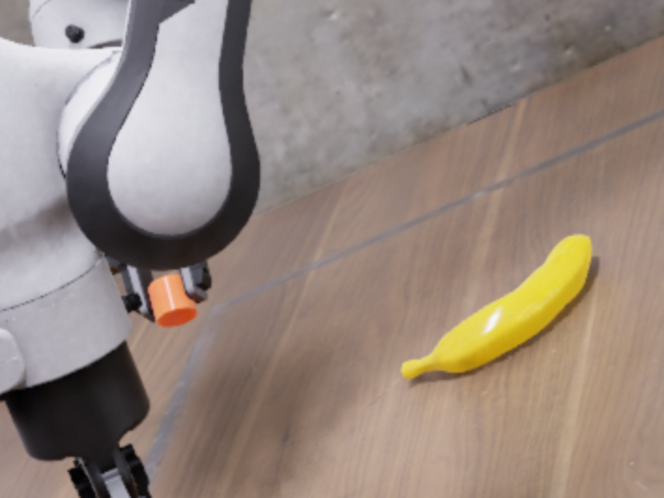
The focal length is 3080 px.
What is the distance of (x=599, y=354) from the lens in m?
2.04

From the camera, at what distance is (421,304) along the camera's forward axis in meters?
2.33

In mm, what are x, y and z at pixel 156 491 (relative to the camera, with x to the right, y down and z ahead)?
(-127, 176, 2228)

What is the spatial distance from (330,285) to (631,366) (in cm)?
53.1

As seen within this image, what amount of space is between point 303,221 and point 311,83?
0.442ft

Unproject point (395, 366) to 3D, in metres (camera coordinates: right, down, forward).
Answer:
(0.046, 0.084, 2.225)

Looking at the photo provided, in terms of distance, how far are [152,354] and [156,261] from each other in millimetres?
967

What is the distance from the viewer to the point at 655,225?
2.23m

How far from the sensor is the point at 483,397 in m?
2.08

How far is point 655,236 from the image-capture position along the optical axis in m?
2.21

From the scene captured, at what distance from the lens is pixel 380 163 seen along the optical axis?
275.5 centimetres

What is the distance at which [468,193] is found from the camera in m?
2.54

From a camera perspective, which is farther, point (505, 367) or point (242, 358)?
point (242, 358)

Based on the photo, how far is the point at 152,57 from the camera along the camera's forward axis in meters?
1.56

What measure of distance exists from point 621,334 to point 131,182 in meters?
0.58

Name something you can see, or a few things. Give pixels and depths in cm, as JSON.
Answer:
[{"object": "banana", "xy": [567, 270], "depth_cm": 215.4}, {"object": "orange cap", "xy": [173, 306], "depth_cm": 195.7}]
